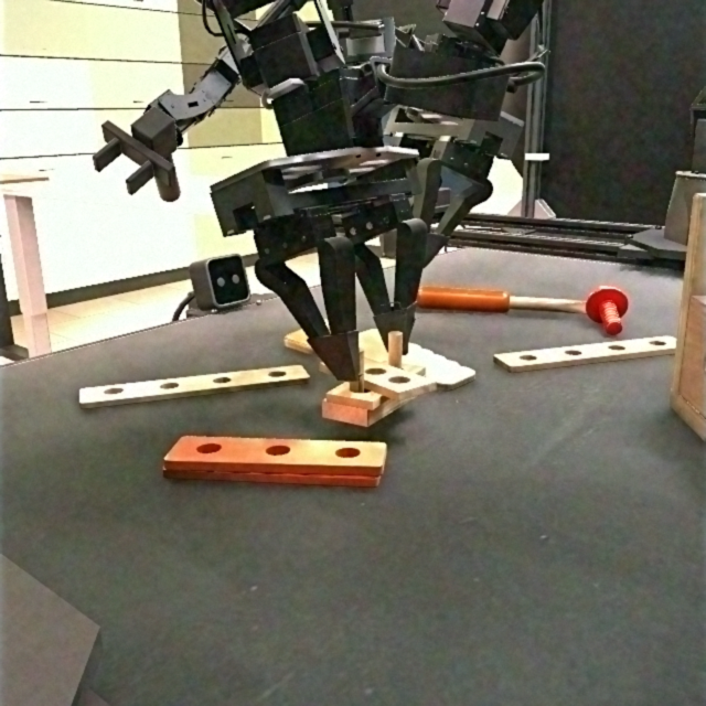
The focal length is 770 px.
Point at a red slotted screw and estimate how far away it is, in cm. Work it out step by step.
Position in the image: (601, 311)
Opposite edges: (597, 322), (623, 292)
Size in pixels = √((623 - 597)² + (322 - 292)²) = 40 px
Actual size ≈ 3.3 cm
Depth = focal length · actual size / size in pixels = 770 · 3.3 / 40 = 63.5 cm
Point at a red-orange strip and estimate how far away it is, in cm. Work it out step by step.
Position in the image: (222, 453)
Opposite edges: (168, 452), (384, 459)
Size in pixels = √((384 - 168)² + (459 - 452)²) = 216 px
Actual size ≈ 11.0 cm
Depth = focal length · actual size / size in pixels = 770 · 11.0 / 216 = 39.2 cm
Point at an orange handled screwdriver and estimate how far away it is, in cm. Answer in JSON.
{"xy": [489, 305], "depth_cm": 68.3}
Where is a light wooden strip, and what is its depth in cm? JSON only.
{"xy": [630, 348], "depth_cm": 56.6}
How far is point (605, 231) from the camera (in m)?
1.094
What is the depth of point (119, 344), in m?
0.620
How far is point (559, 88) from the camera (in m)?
1.108
